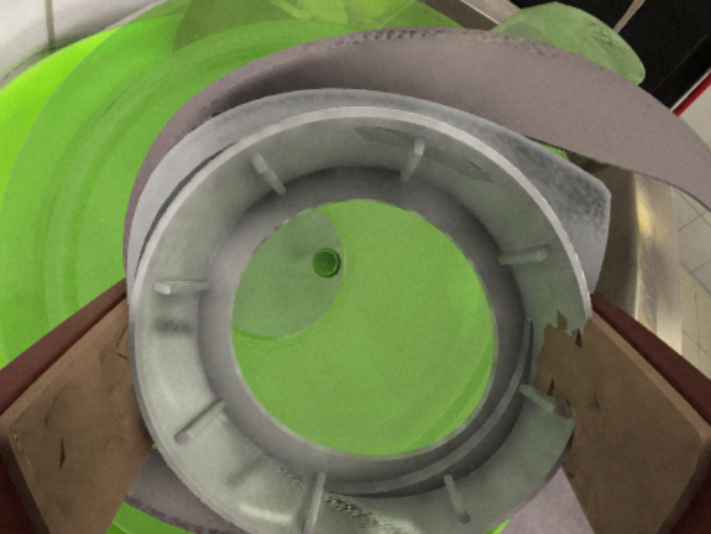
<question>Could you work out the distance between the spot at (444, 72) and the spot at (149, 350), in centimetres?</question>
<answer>~5.6 centimeters.</answer>
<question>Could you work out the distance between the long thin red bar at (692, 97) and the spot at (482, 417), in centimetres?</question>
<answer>~136.1 centimeters.</answer>
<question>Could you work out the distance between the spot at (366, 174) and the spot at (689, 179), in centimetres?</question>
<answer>~5.4 centimeters.</answer>
